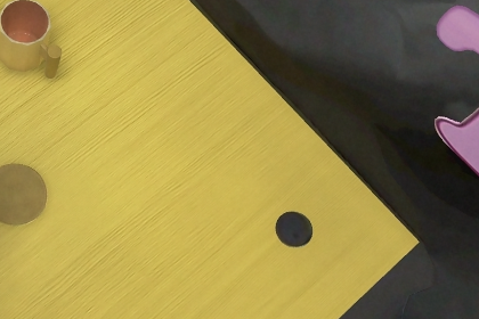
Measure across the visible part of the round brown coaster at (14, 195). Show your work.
Physical size ≈ 9.8 cm
Edge pixels: (15, 164), (15, 225)
Apparent size = 225 - 164 = 61 px
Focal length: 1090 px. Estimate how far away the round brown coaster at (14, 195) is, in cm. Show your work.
Distance = focal length · physical size / apparent size = 1090 · 9.8 / 61 = 175.1 cm
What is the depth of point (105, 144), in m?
1.72
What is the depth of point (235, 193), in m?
1.72
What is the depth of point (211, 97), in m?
1.76
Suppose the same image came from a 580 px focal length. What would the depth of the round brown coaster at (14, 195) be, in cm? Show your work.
Distance = focal length · physical size / apparent size = 580 · 9.8 / 61 = 93.2 cm
